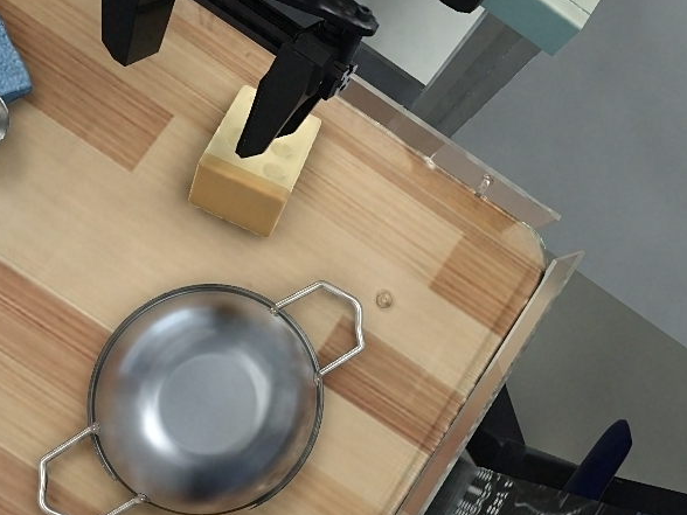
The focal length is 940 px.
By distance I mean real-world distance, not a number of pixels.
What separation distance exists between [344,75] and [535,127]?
0.69m

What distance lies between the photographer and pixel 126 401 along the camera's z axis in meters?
0.35

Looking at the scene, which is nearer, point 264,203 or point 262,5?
point 262,5

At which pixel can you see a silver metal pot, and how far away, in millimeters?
(162,413), 350 millimeters

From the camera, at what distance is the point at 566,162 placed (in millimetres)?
968

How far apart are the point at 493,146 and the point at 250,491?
65.7cm

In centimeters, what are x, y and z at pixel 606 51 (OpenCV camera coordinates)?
(28.2, -22.0, 99.1)

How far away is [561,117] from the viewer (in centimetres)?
97.4

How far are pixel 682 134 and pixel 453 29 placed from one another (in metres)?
0.35

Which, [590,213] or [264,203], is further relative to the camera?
[590,213]

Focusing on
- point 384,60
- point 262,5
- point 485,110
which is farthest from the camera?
point 485,110

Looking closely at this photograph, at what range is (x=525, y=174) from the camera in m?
0.96

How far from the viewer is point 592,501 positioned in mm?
302

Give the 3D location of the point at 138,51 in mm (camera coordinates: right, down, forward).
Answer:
(-74, -74, 342)

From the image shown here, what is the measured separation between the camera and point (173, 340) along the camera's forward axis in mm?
357

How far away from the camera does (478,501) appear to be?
40.0 cm

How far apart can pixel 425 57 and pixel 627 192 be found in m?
0.32

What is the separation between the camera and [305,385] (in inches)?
14.61
